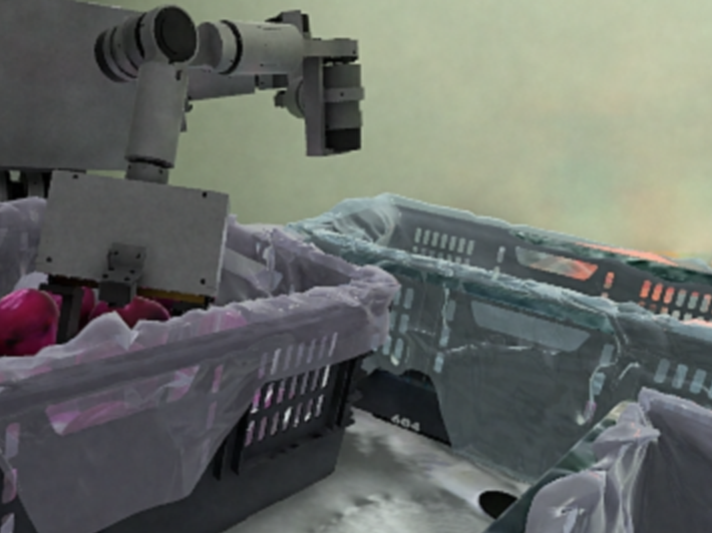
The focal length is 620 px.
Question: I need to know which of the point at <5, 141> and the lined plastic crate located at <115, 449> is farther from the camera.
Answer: The point at <5, 141> is further away.

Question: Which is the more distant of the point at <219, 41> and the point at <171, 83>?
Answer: The point at <219, 41> sits farther back.

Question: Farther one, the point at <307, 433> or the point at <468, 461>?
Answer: It's the point at <468, 461>.

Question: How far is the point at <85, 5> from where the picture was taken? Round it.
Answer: 81cm.

